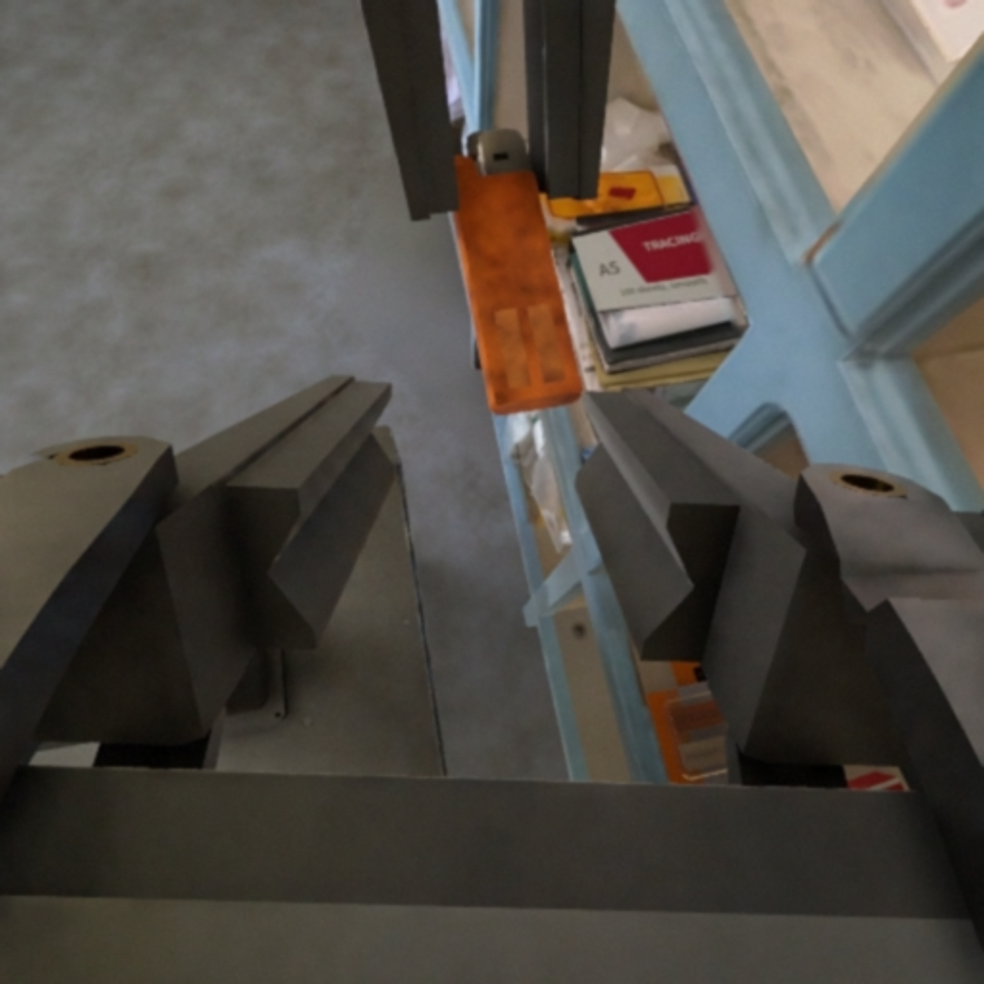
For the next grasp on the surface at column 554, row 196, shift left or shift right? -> right
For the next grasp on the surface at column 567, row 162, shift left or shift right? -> right
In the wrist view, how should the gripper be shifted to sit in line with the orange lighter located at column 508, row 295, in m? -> right: 0.005 metres, up: 0.026 metres
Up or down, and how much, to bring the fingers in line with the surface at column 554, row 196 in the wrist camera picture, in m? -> up: 0.049 metres
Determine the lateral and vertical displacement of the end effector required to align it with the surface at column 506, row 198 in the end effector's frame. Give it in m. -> right: 0.005 metres, up: 0.049 metres
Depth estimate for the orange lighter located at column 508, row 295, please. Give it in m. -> 0.132 metres
